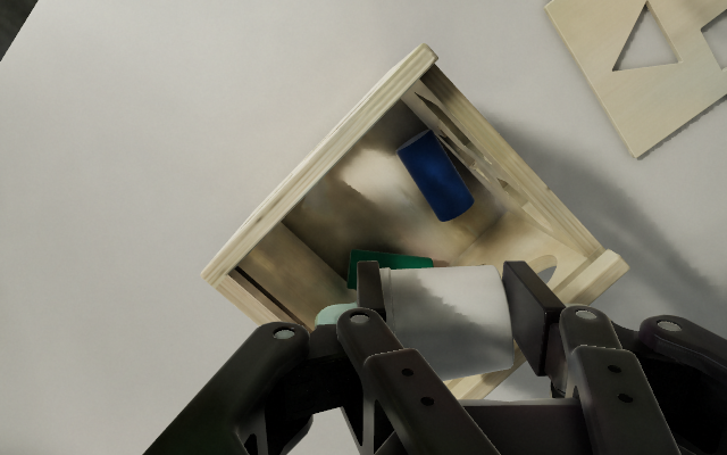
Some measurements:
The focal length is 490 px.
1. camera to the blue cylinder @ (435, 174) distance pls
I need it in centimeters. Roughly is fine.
Its depth is about 32 centimeters.
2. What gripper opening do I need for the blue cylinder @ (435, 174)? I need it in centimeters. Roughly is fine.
3 centimeters, roughly.
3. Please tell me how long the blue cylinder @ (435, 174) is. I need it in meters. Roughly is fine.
I make the blue cylinder @ (435, 174) about 0.06 meters.
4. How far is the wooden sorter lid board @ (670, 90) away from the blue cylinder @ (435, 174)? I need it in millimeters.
About 181 millimeters apart.
